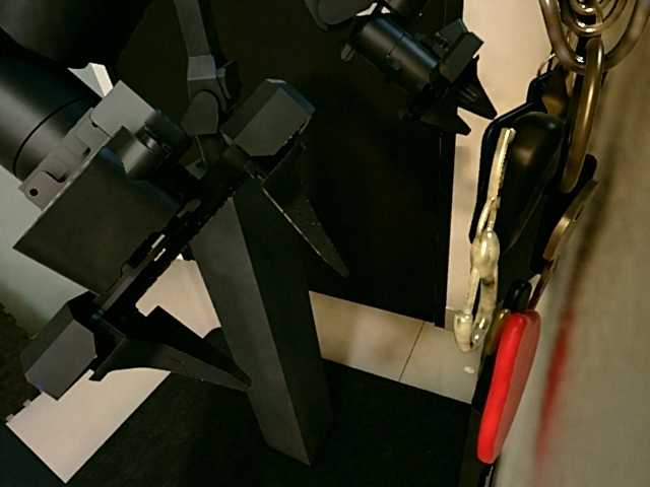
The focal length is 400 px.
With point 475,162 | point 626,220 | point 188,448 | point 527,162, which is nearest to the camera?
point 626,220

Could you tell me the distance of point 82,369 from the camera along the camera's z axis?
183 millimetres

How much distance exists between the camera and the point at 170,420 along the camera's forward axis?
1.202m

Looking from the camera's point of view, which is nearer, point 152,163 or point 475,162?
point 152,163

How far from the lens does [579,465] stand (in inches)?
2.62

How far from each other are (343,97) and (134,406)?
45.04 inches

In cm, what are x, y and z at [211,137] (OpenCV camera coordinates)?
(-17.5, -16.4, 61.2)

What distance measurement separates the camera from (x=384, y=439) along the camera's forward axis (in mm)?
1069

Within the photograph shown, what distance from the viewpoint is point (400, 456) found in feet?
3.373

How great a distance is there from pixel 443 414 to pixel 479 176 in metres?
1.106

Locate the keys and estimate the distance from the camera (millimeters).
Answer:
(515, 202), 97 millimeters

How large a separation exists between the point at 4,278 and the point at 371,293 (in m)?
1.262

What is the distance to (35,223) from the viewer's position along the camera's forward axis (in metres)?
0.125

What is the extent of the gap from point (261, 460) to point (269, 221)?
2.391 ft

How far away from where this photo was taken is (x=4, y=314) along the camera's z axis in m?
1.280

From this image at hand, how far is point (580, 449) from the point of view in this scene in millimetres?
68

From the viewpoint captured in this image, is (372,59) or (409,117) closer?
(372,59)

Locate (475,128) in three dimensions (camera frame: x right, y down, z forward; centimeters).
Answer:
(36.5, -27.9, 96.0)
